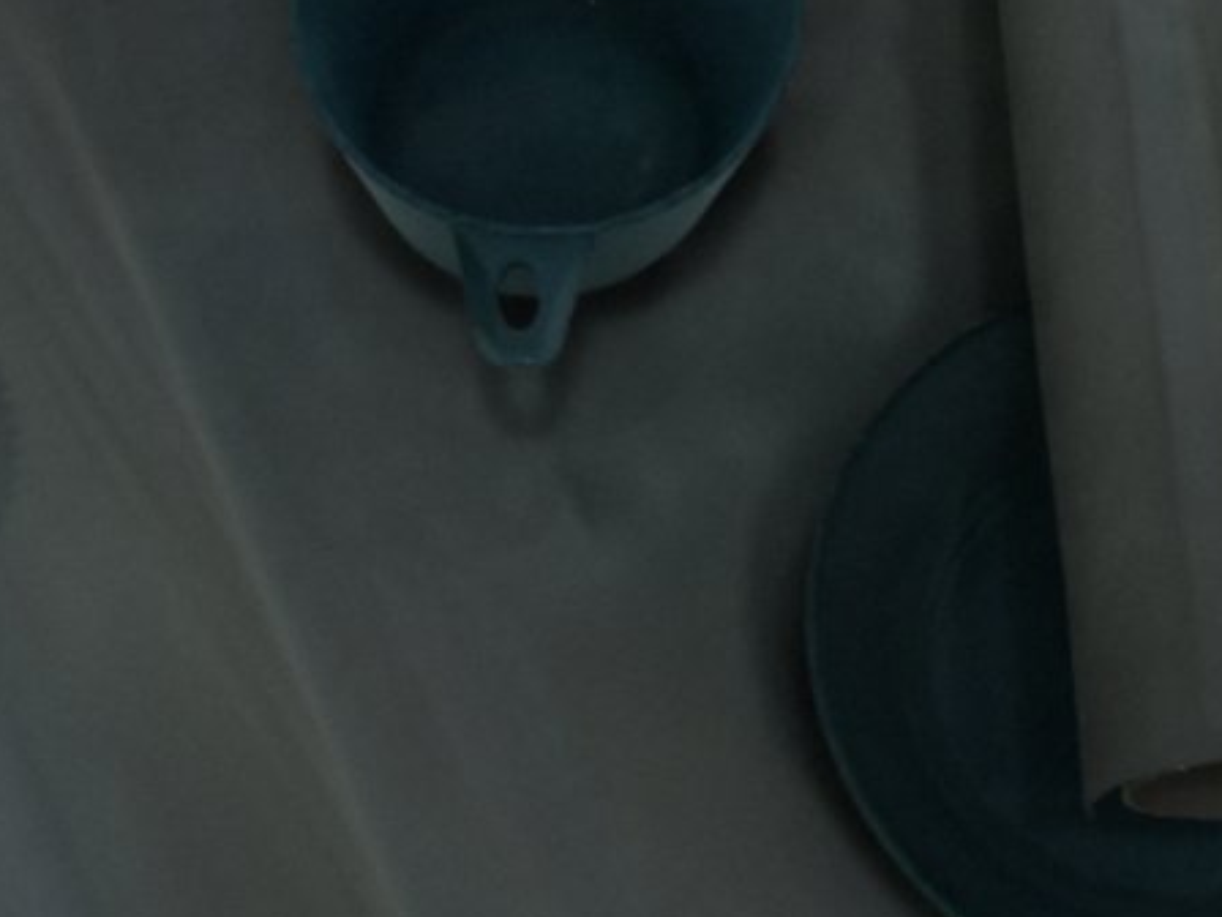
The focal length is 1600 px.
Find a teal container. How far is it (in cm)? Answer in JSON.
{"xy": [473, 121], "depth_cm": 34.6}
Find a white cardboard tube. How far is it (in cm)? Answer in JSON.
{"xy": [1144, 356], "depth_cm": 25.6}
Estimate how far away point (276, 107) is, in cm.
35.0
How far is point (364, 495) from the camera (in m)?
0.32
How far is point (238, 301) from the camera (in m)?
0.33
